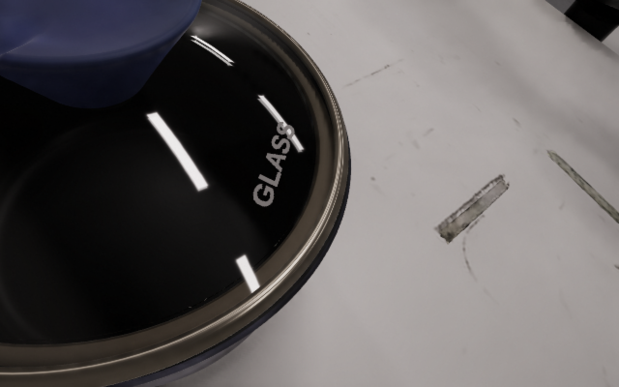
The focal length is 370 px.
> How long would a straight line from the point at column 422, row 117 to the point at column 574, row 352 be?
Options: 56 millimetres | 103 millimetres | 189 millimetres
189 millimetres
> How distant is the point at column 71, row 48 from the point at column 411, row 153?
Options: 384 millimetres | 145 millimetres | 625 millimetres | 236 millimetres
236 millimetres
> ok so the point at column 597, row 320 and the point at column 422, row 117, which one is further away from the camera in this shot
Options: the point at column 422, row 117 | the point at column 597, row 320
the point at column 422, row 117
